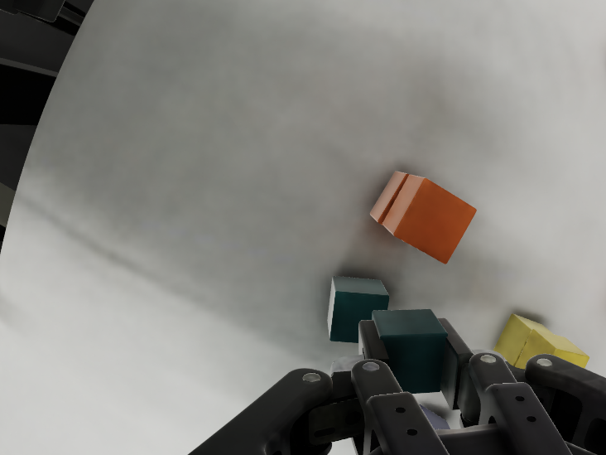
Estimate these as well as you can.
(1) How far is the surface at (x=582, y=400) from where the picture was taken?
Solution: About 93 millimeters from the camera.
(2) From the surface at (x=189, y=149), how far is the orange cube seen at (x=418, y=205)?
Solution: The distance is about 116 millimeters.
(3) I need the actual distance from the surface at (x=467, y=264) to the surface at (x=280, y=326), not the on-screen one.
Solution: Around 106 millimeters.
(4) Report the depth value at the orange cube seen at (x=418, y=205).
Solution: It's roughly 154 millimeters from the lens.
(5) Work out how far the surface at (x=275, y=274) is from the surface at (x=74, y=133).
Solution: The distance is about 135 millimeters.
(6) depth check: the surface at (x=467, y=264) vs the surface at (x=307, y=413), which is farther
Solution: The surface at (x=467, y=264) is the farther one.
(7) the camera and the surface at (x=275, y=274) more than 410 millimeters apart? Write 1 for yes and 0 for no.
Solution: 0
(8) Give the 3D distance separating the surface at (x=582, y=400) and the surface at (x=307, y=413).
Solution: roughly 81 millimeters
